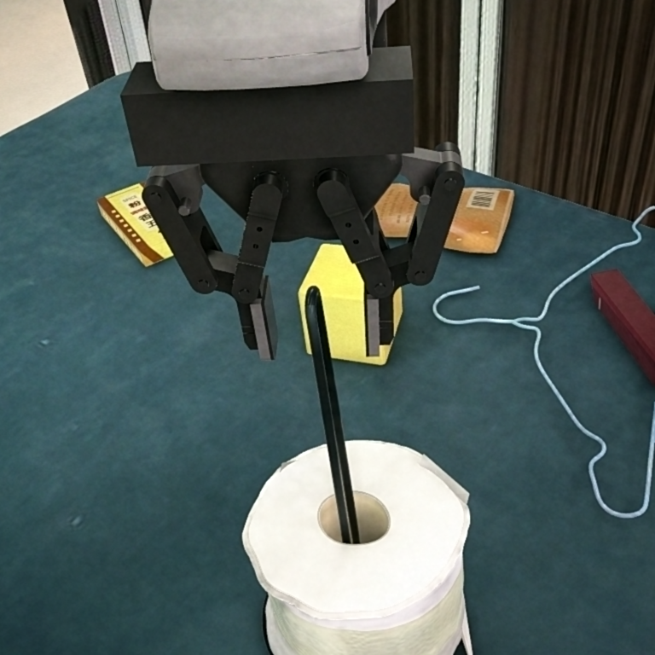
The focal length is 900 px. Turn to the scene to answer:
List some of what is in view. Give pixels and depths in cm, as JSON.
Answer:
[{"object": "dark red long box", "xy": [623, 310], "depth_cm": 76.5}, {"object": "light blue clothes hanger", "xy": [583, 430], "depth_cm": 67.3}]

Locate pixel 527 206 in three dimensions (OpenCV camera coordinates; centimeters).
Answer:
(20.9, -12.6, 94.6)

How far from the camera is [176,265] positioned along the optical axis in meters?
0.914

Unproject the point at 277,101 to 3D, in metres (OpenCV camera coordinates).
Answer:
(-0.015, -0.070, 0.278)

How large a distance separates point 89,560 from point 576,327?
0.450m

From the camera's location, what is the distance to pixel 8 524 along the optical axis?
681mm

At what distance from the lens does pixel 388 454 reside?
0.571 meters

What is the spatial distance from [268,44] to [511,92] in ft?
3.413

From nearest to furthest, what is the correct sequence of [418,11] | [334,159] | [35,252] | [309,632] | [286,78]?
[286,78] → [334,159] → [309,632] → [35,252] → [418,11]

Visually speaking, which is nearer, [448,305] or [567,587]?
[567,587]

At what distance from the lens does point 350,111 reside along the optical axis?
279mm

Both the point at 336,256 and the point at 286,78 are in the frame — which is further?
the point at 336,256

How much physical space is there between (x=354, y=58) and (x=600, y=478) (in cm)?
49.3

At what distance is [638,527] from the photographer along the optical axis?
63.6 cm

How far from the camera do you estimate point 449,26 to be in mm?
1229

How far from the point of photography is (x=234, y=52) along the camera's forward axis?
25.8 cm

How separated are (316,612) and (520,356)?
35.5cm

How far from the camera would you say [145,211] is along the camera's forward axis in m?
0.956
